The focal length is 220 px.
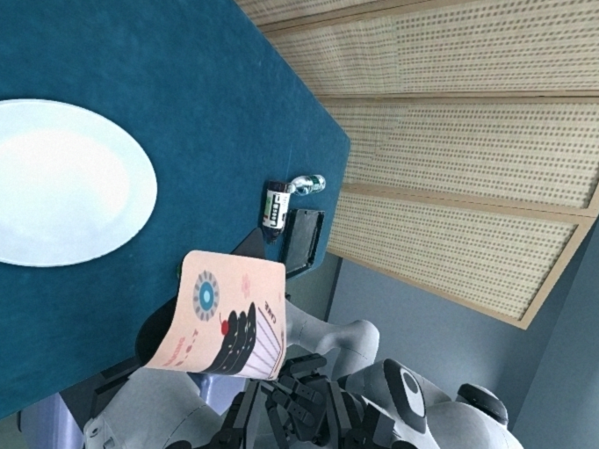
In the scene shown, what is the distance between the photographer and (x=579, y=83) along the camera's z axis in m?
0.809

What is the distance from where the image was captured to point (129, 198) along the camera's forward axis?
1.151 feet

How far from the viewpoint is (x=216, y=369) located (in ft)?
0.667

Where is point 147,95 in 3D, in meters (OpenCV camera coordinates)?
(-0.235, -0.201, 0.335)

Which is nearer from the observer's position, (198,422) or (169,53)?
(169,53)

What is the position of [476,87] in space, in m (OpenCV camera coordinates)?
(0.772, -0.602, 0.958)

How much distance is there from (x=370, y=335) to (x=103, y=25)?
0.930m

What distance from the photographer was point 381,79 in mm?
1060

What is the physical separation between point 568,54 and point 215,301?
4.116ft

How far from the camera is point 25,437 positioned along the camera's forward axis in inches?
28.54

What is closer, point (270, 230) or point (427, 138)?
point (270, 230)

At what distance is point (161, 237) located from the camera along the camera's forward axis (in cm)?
41.6

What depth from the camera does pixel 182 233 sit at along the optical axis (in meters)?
0.452

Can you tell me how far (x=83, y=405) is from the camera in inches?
17.19

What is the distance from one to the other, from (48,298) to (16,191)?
0.149m

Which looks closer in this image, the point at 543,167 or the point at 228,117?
the point at 228,117

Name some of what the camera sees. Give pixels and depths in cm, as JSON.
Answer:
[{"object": "pink folded card", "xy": [250, 333], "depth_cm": 23.8}, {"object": "dark brown bottle", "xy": [275, 205], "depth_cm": 62.9}, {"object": "white plate", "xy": [22, 165], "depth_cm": 25.0}, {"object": "clear plastic bottle", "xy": [316, 186], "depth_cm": 79.1}, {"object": "black tray", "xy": [298, 248], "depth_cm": 94.0}]

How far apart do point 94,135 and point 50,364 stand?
1.098ft
